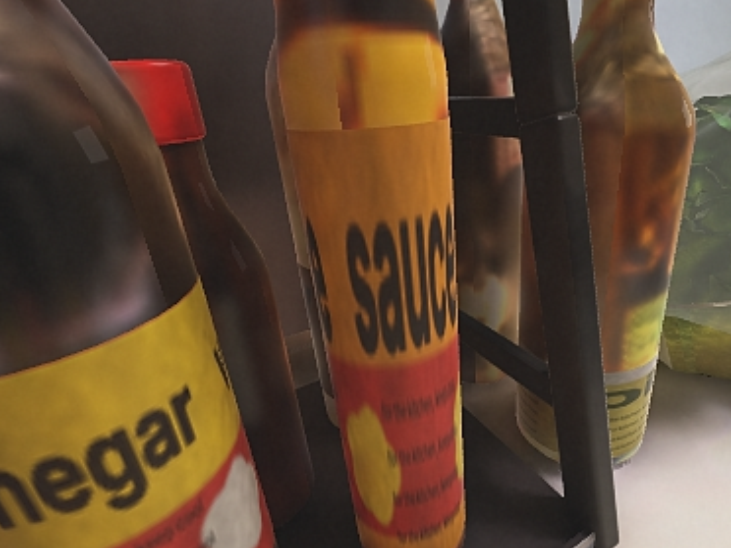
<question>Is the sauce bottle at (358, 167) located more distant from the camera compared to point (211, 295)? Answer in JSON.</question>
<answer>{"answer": false}</answer>
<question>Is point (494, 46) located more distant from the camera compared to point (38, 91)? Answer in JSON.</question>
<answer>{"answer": true}</answer>
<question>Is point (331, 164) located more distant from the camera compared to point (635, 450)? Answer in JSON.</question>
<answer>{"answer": false}</answer>
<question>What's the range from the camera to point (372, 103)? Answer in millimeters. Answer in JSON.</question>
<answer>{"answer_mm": 112}</answer>
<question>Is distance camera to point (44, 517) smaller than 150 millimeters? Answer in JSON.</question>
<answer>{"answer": true}</answer>
